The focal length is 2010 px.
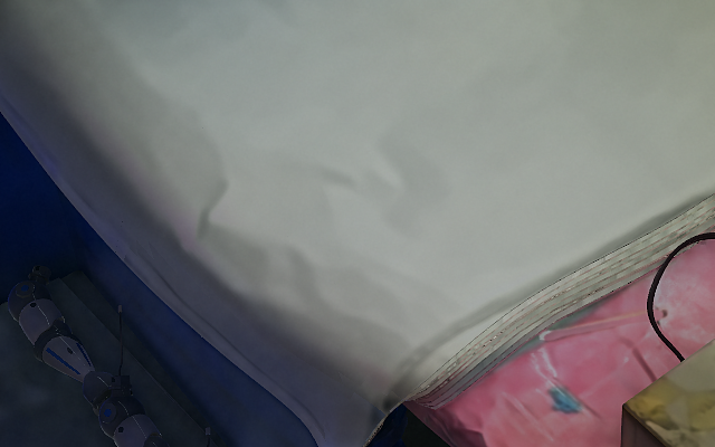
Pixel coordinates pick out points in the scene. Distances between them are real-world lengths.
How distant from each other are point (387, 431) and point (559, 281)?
13.4 cm

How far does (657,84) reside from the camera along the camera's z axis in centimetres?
121.8

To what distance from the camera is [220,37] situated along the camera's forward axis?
50.11 inches

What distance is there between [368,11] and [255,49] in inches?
3.02

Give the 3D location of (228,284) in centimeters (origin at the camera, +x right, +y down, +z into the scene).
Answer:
(-7.5, 3.5, 117.2)

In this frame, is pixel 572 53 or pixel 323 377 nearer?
pixel 323 377

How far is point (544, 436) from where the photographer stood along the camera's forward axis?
1.086 metres

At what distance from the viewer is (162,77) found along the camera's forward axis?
125.5cm

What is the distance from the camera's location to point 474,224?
1.160 m

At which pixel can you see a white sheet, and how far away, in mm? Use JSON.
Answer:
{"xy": [575, 295], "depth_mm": 1138}

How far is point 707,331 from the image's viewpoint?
44.19 inches

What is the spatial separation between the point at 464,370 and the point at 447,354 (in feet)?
0.050

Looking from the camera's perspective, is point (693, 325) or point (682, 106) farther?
point (682, 106)

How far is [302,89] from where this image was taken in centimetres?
123.7

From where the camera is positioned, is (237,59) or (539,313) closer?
(539,313)

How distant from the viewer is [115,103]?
1.255m

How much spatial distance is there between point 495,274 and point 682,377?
0.466 feet

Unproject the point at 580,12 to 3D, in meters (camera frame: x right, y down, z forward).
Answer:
(0.140, -0.132, 1.263)
